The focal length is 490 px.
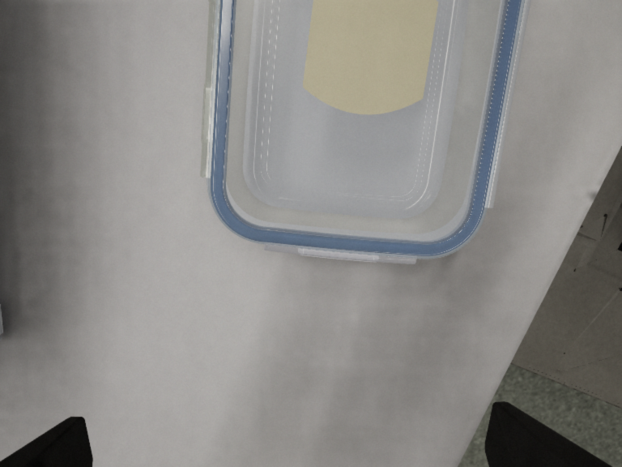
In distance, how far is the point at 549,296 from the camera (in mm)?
613

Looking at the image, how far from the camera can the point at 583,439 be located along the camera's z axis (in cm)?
94.8

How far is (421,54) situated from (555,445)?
10.8 cm

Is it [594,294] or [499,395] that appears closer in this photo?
[594,294]

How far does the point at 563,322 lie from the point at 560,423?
0.439 metres

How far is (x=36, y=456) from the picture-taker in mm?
86

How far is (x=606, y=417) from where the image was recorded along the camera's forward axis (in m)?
0.937

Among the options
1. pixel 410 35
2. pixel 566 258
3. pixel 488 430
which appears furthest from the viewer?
pixel 566 258

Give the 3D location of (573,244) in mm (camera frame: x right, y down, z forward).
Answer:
(324, 14, 601)

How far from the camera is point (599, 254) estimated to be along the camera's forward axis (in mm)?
605

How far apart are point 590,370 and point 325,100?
0.647m

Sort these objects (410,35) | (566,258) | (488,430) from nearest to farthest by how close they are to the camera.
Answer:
(488,430) → (410,35) → (566,258)

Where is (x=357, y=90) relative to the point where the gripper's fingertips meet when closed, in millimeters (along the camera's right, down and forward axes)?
(19, -87, 38)

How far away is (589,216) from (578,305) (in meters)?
0.115

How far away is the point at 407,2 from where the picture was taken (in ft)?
0.461

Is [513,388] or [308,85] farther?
[513,388]

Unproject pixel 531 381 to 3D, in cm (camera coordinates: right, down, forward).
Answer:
(41.9, 28.0, 92.2)

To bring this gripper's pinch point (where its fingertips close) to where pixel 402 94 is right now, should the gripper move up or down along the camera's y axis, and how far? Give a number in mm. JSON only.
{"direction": "up", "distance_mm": 86}

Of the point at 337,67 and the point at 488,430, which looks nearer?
the point at 488,430

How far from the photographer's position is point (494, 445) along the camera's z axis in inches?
4.16

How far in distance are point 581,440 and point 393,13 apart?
1.060 m

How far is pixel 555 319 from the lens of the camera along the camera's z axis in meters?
0.620

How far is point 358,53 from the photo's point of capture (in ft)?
0.471

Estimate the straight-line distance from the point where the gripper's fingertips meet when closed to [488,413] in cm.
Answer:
94.9

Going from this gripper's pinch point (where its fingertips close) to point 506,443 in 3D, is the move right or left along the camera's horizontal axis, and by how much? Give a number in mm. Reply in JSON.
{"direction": "right", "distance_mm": 45}

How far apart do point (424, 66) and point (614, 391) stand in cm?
67.0

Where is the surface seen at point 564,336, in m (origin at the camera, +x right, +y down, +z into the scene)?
(0.327, 0.132, 0.625)
